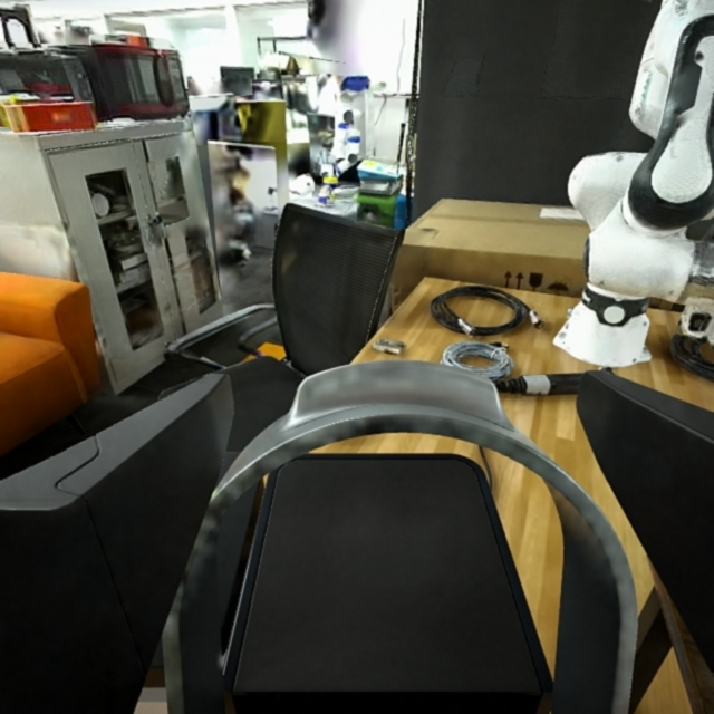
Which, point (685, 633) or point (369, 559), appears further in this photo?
point (685, 633)

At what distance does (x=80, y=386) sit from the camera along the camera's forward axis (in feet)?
5.92

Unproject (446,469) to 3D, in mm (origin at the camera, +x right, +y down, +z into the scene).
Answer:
(50, 62, 265)

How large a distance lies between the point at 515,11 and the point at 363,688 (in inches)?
78.60

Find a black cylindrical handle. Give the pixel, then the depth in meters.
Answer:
(531, 387), 0.853 meters

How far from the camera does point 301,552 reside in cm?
21.8

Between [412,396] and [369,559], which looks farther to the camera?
[369,559]

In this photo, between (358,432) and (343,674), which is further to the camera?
(343,674)

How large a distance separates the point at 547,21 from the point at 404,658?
1.96m

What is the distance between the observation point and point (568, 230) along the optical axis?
1.46 m

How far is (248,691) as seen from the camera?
0.553 ft

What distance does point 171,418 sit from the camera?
82 millimetres

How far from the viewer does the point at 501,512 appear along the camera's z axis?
0.64 meters

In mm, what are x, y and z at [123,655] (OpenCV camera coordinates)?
(-34, 43, 69)

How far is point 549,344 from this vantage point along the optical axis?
3.430 feet

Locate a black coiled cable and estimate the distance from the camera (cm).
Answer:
(466,327), 106.4 cm

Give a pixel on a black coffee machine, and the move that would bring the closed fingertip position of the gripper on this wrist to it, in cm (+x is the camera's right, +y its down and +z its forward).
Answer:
(454, 619), offset (2.8, 9.6, 8.0)

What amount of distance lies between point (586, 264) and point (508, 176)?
1.30m

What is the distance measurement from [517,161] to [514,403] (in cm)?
130.4

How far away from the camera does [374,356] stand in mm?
1001
